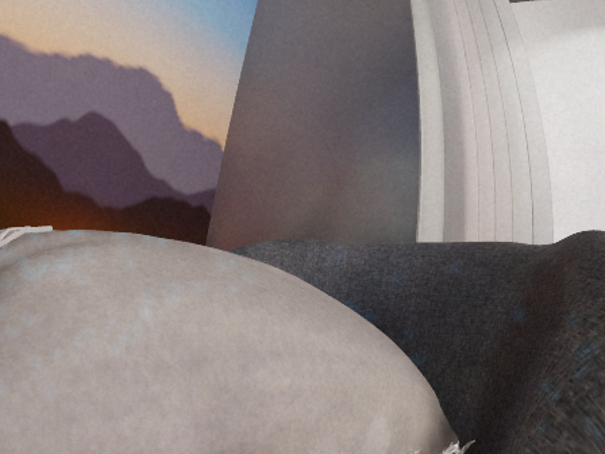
* **more remote of the fringed cushion @ (151, 368) and the point at (359, 16):** the point at (359, 16)
* **depth order the point at (29, 230) vs the point at (345, 42) - farther:** the point at (345, 42)
* **the point at (386, 261) camera depth:** 746 mm
* **distant one of the point at (476, 370), the point at (107, 389):** the point at (476, 370)
* **camera depth of the point at (201, 338):** 79 mm
* **3D dist the fringed cushion @ (151, 368) to the point at (359, 16):** 1500 mm
* **the point at (107, 389) distance from the point at (201, 338):** 27 mm
